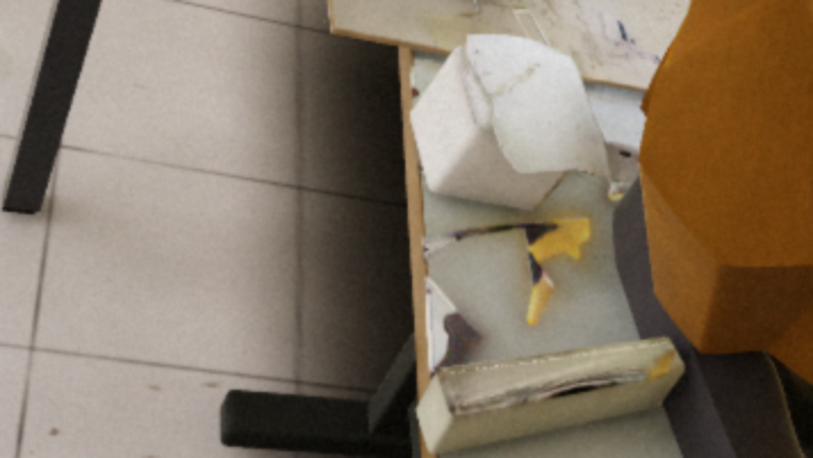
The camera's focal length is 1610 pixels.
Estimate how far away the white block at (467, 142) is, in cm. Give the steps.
Physical span ≈ 11.5 cm
Opposite edges: (426, 92), (523, 209)
Apparent span = √((523 - 426)² + (209 - 92)²) = 152 px
Depth = focal length × physical span / apparent span = 1610 × 11.5 / 152 = 121.8 cm
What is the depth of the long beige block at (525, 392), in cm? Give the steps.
Physical span ≈ 19.1 cm
Opposite edges: (416, 416), (680, 359)
Apparent span = √((680 - 416)² + (416 - 359)²) = 270 px
Depth = focal length × physical span / apparent span = 1610 × 19.1 / 270 = 113.9 cm
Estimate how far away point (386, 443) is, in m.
1.87
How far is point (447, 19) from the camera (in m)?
1.31
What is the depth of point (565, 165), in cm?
115.0
